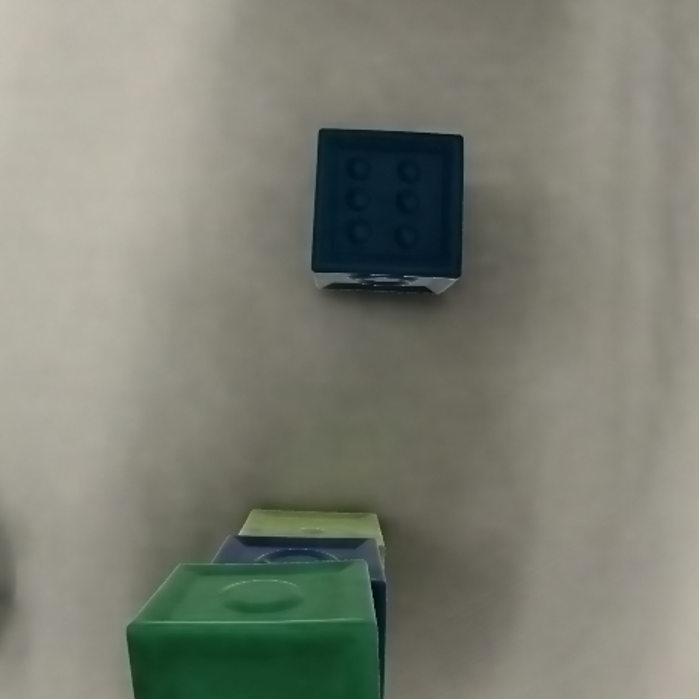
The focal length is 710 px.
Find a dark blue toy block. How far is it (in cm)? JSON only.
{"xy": [377, 221], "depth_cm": 25.2}
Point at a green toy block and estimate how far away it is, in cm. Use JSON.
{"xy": [204, 649], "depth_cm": 13.4}
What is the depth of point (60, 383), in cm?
30.2
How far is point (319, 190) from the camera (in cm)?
25.2
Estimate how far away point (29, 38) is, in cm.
32.1
